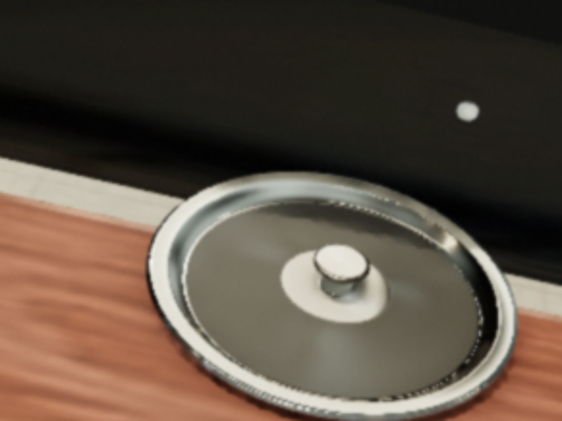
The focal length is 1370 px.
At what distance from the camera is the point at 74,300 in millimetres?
343

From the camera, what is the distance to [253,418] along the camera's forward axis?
0.32 metres

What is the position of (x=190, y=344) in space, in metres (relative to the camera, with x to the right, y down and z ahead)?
(-0.021, 0.032, 0.330)

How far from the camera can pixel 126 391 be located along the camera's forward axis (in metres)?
0.32

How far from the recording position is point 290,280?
35.8cm

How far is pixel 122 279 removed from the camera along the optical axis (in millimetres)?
352

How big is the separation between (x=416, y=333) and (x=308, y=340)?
0.03 m

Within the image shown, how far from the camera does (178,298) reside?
0.35 meters

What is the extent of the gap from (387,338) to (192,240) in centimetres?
6.0

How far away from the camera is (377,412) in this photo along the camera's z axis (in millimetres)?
322

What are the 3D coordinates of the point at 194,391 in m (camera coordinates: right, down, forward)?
(-0.020, 0.042, 0.324)

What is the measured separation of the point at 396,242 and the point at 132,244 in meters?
0.07

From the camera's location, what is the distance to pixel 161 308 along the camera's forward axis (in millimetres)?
339

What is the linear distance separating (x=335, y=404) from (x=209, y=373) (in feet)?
0.10
